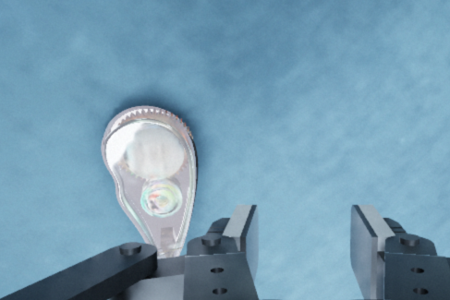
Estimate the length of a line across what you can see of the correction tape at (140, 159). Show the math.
True size ≈ 3.9 cm
Edge pixels: (116, 195), (197, 166)
Size in the image = √((197 − 116)² + (195 − 166)²) = 86 px
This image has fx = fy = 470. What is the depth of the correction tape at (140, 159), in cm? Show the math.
Distance from the camera = focal length × true size / size in the image = 470 × 3.9 / 86 = 21.3 cm
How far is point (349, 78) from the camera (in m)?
0.23
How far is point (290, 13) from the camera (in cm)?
20.8
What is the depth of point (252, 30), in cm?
20.9
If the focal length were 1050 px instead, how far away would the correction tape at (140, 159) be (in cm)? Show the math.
Distance from the camera = focal length × true size / size in the image = 1050 × 3.9 / 86 = 47.6 cm
